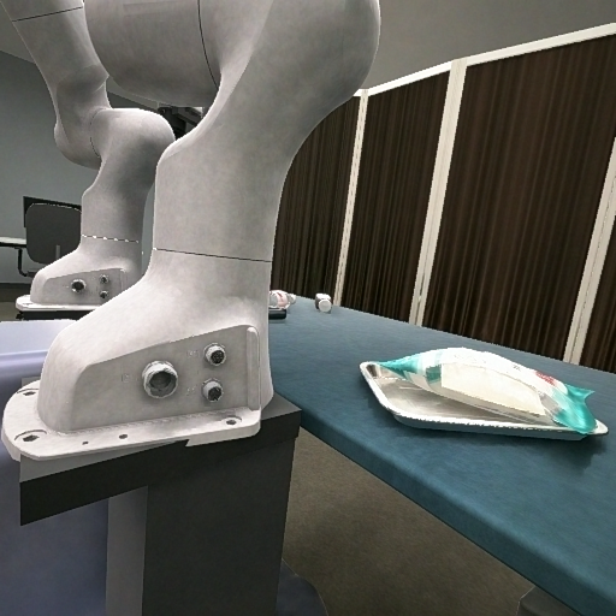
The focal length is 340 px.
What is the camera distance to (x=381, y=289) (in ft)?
5.323

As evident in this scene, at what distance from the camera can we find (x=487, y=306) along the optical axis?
1329 millimetres

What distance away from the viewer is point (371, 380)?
1.438ft

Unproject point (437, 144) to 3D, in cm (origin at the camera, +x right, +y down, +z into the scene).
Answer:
(54.2, -68.3, 141.2)

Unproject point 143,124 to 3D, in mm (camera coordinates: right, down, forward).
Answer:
(-291, -325, 598)

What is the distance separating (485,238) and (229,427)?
53.25 inches

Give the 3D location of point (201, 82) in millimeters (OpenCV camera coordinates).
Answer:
(-90, -191, 285)

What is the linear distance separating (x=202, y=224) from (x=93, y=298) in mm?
503

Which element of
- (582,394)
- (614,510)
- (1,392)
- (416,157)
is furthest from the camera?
(416,157)

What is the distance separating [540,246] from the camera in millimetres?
1218

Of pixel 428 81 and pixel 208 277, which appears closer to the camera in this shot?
pixel 208 277

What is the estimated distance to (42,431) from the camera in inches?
9.20

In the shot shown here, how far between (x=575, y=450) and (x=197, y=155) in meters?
0.465

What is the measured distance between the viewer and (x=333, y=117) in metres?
1.705

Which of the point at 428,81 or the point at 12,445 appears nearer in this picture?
the point at 12,445

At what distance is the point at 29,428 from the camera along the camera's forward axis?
23.3 centimetres

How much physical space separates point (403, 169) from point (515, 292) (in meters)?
0.719

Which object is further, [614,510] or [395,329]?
[395,329]

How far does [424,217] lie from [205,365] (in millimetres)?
1397

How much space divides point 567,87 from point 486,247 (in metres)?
0.575

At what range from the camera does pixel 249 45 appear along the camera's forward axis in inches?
9.56

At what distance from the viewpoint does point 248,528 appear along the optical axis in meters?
0.324

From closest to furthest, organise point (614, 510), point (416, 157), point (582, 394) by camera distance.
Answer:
point (614, 510) < point (582, 394) < point (416, 157)
